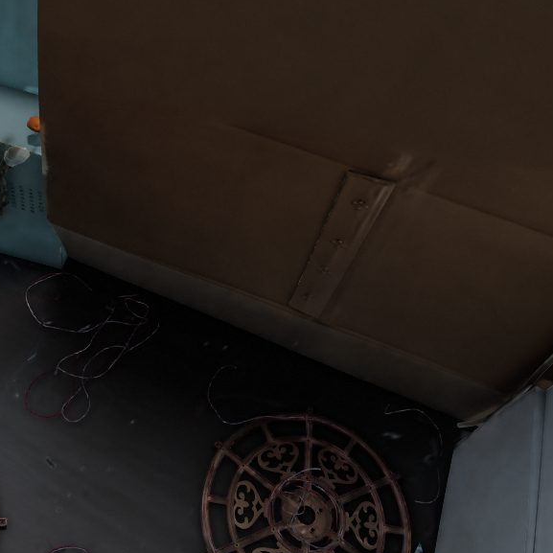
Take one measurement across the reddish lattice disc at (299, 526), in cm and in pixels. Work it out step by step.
True span ~ 26.3 cm
Endpoints: (205, 543), (407, 508)
Apparent span = sqrt((407 - 205)**2 + (543 - 508)**2) = 205 px
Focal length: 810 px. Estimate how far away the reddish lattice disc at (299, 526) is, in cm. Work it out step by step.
Distance from the camera = focal length * true span / apparent span = 810 * 26.3 / 205 = 103.9 cm
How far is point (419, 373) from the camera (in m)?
1.018
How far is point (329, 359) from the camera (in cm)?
111.3
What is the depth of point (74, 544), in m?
0.944
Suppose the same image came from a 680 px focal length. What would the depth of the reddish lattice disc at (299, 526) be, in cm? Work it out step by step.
Distance from the camera = focal length * true span / apparent span = 680 * 26.3 / 205 = 87.2 cm
